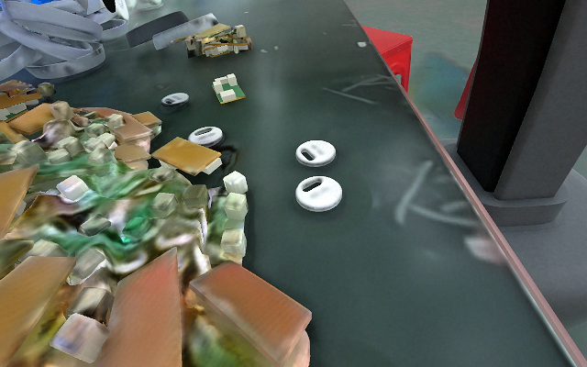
### Tell me how far into the scene the small white disc at (330, 187) sits, measured from the camera.
10.3cm

### What's the depth of the circuit board at (135, 337) in this frame?
5.7cm

### Compare the depth of the spot at pixel (60, 193) and the spot at pixel (572, 189). Which is farther?
the spot at pixel (572, 189)

### What distance is the grey ring at (24, 16) from the camera at?
20.0cm

### closer to camera: the spot at pixel (204, 41) or the spot at pixel (485, 86)?
the spot at pixel (204, 41)

### distance camera the spot at pixel (325, 149)
12.1cm

